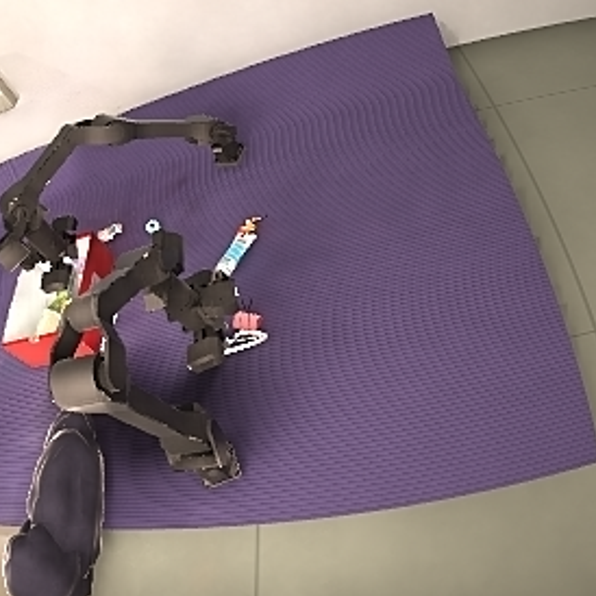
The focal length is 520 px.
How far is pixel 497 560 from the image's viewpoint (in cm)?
65.5

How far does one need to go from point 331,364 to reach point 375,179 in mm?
428

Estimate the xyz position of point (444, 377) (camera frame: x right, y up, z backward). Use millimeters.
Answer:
(240, -127, -819)

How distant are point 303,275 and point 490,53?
821 millimetres

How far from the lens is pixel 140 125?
1.013 m

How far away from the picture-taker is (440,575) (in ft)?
2.190

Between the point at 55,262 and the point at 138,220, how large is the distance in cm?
28.1

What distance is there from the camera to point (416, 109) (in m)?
1.169

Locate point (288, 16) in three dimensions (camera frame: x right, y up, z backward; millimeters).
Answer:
(-3, 703, -1177)

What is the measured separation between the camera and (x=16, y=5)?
102.2 centimetres

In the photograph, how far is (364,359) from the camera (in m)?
0.879

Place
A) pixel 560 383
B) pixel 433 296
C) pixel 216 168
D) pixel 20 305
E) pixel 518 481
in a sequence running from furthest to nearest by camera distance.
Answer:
pixel 216 168, pixel 20 305, pixel 433 296, pixel 560 383, pixel 518 481

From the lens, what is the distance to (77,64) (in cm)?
120.3

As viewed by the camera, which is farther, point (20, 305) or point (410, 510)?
point (20, 305)

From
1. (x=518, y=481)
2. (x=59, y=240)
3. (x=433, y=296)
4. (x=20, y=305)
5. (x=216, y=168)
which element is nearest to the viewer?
(x=518, y=481)

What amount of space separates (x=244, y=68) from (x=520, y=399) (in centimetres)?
104.9

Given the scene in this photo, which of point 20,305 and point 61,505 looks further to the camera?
point 20,305

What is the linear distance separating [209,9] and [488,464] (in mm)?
1151

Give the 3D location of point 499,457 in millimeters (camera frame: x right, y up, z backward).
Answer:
(308, -237, -724)

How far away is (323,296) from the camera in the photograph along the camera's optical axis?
97.2 centimetres

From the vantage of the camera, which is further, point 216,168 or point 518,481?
point 216,168

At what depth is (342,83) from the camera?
49.06 inches

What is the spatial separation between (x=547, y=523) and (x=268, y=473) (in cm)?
44.6
